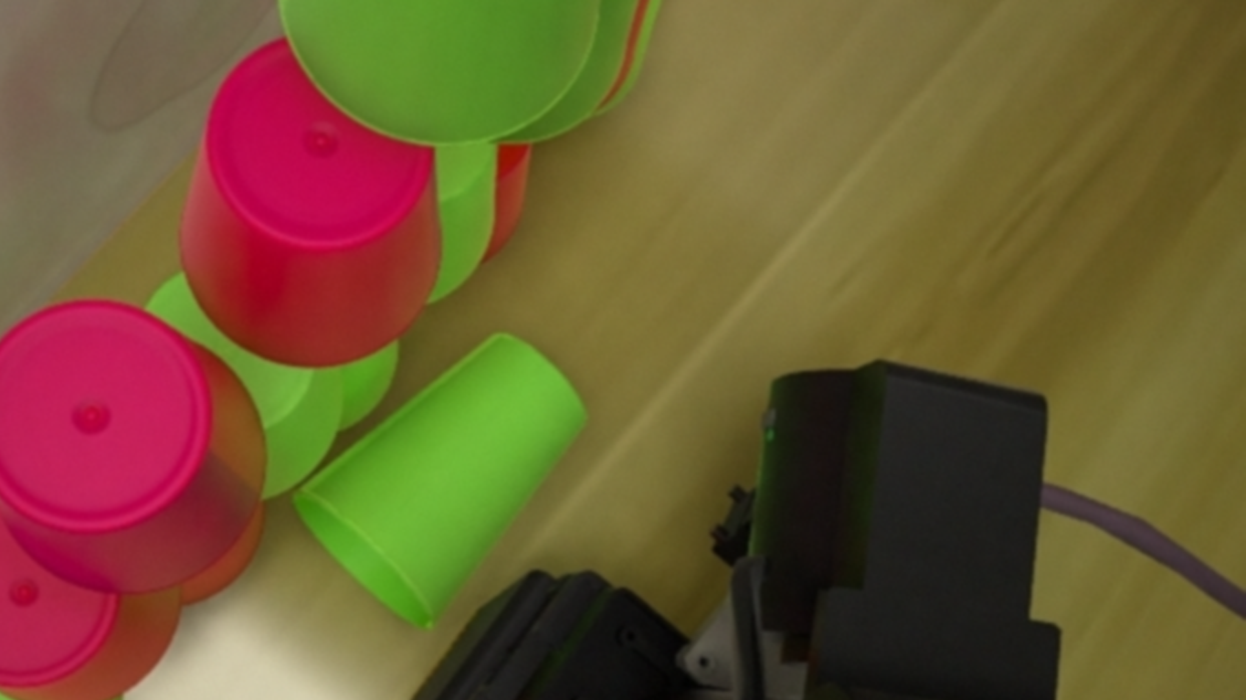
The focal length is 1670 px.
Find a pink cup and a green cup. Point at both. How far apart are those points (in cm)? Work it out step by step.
Pink cup: at (80, 471), depth ~ 29.4 cm
Green cup: at (493, 447), depth ~ 51.2 cm
Offset in the image plane ~ 6.7 cm
Depth offset = 51.2 - 29.4 = 21.8 cm
Distance = sqrt(offset in the image plane**2 + depth offset**2) = sqrt(6.7**2 + 21.8**2) = 22.8 cm
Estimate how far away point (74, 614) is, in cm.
37.2
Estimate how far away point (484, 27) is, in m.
0.265
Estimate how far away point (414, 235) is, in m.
0.328
